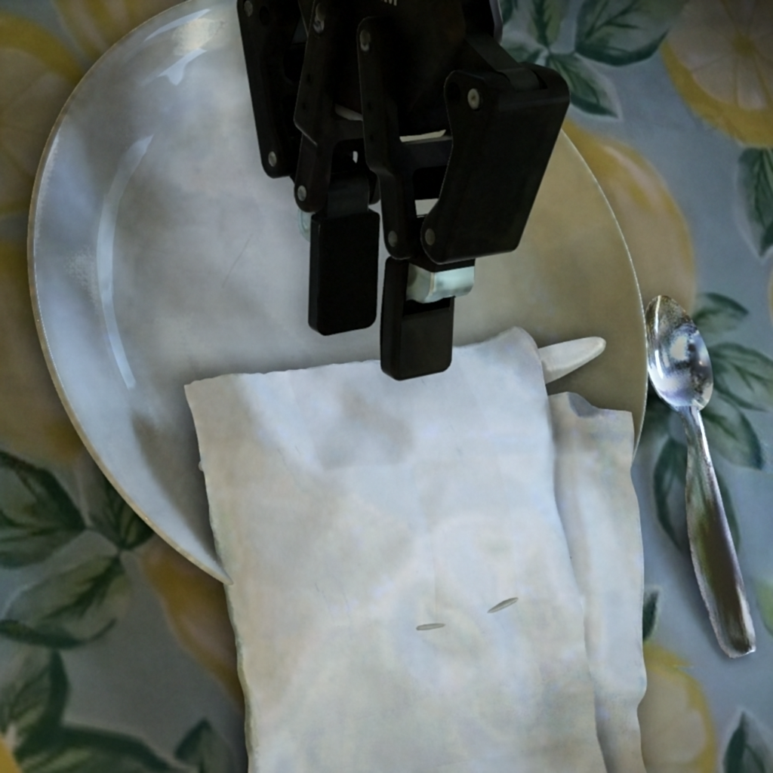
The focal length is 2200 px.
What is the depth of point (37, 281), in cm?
65.0
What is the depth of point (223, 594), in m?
0.678
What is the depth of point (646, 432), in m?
0.772
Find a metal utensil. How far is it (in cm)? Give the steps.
Pixel: (668, 357)
Edges: (662, 295), (747, 654)
Apparent size = √((747 - 662)² + (654 - 295)²) = 369 px
Actual size ≈ 13.0 cm
Depth = focal length × actual size / apparent size = 2200 × 13.0 / 369 = 77.5 cm
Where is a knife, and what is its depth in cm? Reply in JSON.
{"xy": [579, 352], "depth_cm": 73.7}
